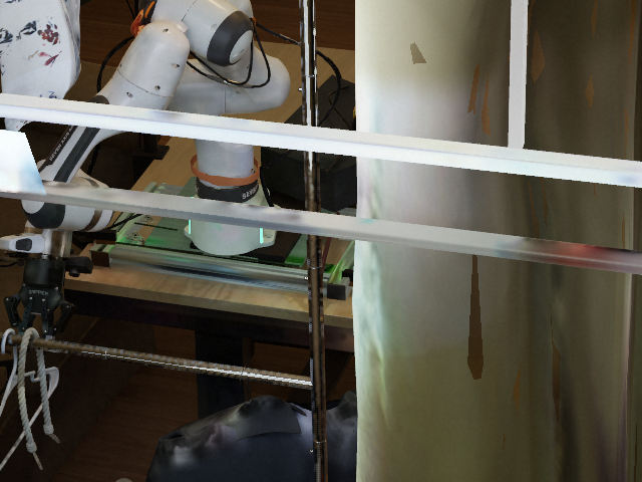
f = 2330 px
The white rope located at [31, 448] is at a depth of 4.19 m.
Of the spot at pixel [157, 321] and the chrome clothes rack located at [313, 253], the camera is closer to the chrome clothes rack located at [313, 253].
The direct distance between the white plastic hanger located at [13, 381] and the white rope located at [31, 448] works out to 0.13 m.
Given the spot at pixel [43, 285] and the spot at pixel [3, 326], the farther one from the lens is the spot at pixel [3, 326].
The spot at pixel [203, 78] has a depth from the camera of 4.42 m.
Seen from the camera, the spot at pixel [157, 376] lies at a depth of 5.65 m.
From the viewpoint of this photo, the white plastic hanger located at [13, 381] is 4.20 m away.
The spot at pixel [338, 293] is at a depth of 4.52 m.
